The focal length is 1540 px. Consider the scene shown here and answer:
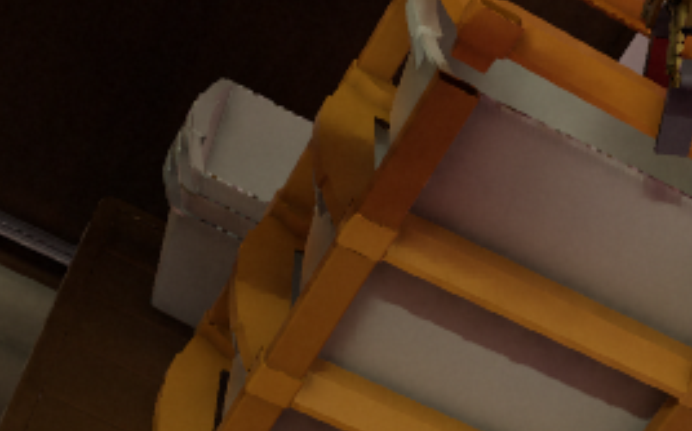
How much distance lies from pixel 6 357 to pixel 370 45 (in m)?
0.953

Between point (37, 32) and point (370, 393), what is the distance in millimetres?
894

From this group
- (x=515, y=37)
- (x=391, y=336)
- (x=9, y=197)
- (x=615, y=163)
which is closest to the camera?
(x=515, y=37)

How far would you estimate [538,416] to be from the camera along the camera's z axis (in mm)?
1218

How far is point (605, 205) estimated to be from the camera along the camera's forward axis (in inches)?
44.28

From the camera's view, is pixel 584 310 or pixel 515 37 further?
pixel 584 310

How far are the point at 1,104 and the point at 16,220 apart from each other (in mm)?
170

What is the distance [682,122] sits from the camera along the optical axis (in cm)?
104.0

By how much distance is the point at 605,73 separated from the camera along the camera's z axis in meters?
1.050

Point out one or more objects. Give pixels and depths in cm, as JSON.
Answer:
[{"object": "post", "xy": [417, 135], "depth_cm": 105.5}]

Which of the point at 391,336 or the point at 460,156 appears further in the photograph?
the point at 391,336

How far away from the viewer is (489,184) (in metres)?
1.120

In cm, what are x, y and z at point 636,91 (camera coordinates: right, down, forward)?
(19.9, -8.5, 105.6)

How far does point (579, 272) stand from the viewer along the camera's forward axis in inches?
45.66

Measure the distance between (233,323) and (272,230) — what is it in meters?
0.155

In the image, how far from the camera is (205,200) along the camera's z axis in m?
1.434

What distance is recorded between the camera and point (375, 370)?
1200mm

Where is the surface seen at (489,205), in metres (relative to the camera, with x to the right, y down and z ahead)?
(0.105, -0.008, 1.130)
